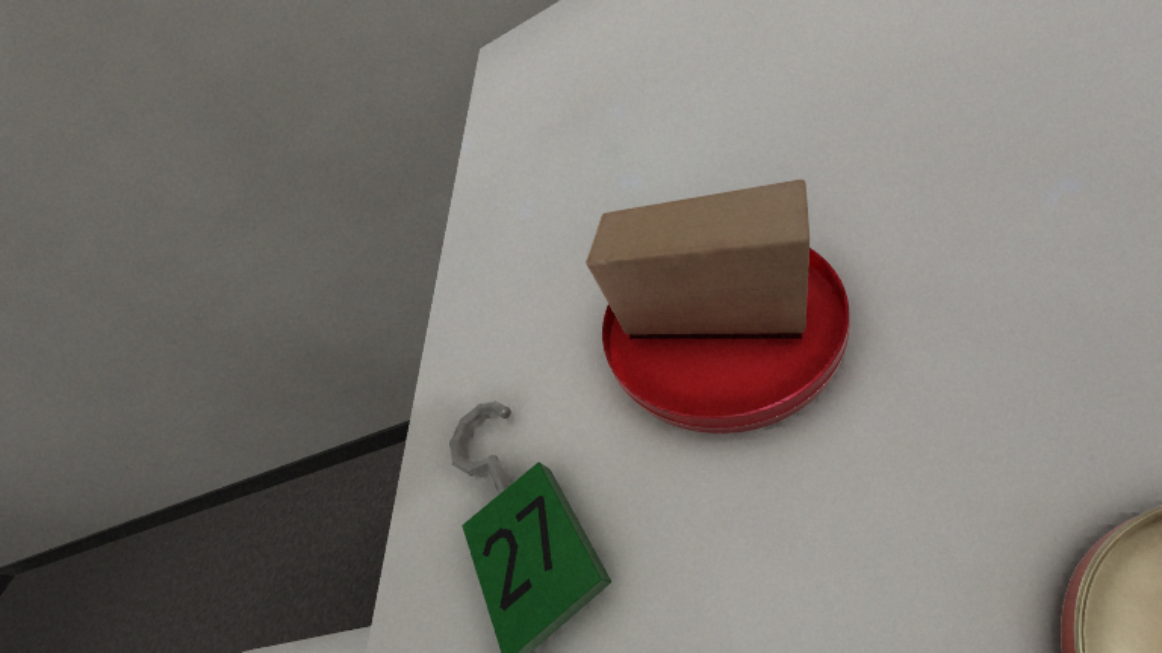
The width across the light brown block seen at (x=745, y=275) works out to 4.4 cm.
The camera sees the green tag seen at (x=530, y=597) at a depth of 8.4 cm.
